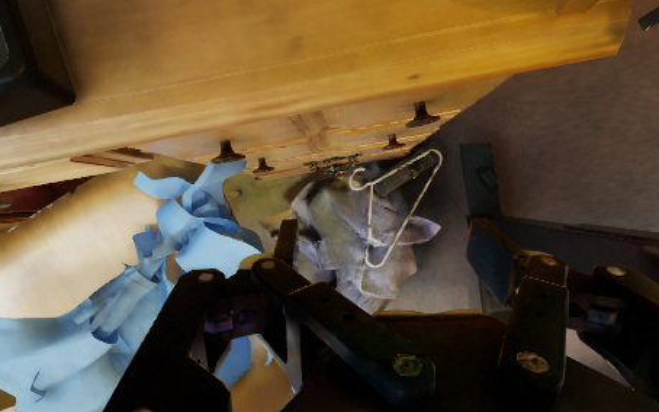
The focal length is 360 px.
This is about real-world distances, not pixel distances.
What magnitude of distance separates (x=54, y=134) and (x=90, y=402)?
15.36 inches

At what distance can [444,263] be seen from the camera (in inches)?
39.61

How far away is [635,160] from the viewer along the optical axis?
3.206 feet

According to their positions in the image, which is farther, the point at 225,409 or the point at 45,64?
the point at 45,64

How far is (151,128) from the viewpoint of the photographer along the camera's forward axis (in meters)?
0.242

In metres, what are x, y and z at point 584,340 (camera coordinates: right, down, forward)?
(0.085, 0.045, 0.120)

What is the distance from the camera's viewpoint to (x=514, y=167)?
0.990 meters

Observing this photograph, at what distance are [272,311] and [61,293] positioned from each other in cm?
64.2

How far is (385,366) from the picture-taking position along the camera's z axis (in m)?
0.072

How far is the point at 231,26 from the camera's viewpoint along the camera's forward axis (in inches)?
8.93

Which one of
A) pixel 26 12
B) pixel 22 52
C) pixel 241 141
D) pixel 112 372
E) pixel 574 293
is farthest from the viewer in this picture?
pixel 112 372

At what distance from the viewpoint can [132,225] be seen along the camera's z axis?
58.8cm

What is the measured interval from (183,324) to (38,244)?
2.178ft

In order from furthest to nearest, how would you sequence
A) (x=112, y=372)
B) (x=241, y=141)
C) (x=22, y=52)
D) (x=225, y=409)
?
(x=112, y=372) > (x=241, y=141) > (x=22, y=52) > (x=225, y=409)

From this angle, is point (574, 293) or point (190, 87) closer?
point (574, 293)

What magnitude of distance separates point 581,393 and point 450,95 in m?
0.290

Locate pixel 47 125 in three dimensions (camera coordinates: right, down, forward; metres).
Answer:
(-0.181, -0.052, 0.235)

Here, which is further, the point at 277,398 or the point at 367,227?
the point at 367,227

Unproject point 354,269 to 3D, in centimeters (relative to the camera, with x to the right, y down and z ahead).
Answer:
(6.4, 15.7, 90.4)

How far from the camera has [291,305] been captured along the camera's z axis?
9.5 centimetres

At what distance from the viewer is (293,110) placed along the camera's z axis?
0.244 metres

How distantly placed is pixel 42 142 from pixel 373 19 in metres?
0.229

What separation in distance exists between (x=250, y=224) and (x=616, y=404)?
991 millimetres
